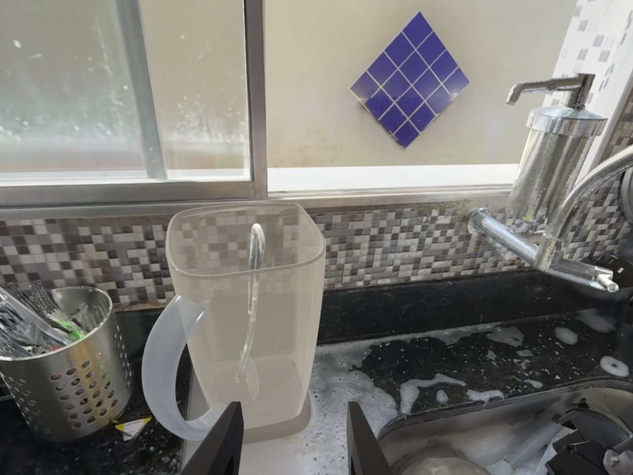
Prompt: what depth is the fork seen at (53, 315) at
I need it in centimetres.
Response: 39.3 centimetres or so.

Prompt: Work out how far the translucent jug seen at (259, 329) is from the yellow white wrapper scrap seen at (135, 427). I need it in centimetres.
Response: Roughly 22.4 centimetres in a straight line.

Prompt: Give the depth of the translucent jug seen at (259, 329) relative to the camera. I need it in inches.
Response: Looks like 12.5 inches.

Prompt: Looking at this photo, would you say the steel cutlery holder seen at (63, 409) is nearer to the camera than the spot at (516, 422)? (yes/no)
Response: Yes

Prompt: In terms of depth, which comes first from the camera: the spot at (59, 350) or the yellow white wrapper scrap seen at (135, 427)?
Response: the spot at (59, 350)

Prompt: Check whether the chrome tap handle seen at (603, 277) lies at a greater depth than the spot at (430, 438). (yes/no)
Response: No

